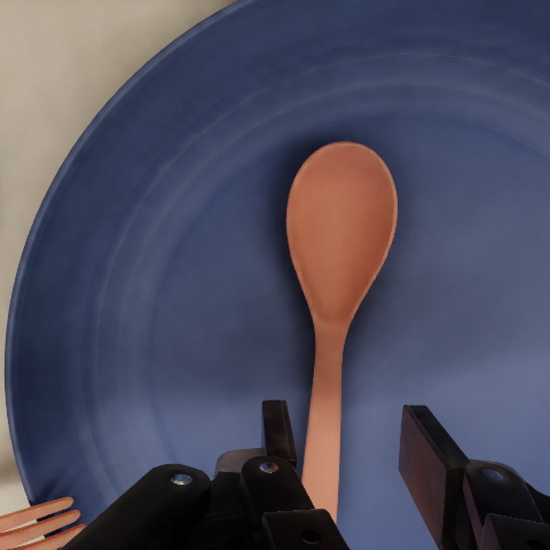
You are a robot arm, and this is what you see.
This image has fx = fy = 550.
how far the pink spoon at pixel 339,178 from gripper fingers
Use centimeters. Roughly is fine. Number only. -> 8
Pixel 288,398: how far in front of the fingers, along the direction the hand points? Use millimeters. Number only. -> 29
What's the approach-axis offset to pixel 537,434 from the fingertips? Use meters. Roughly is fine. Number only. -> 0.03
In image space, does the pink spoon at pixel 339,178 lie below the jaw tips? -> no
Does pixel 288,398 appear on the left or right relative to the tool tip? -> left
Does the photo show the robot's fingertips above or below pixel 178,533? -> above
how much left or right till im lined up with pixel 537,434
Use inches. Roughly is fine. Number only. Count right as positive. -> +3
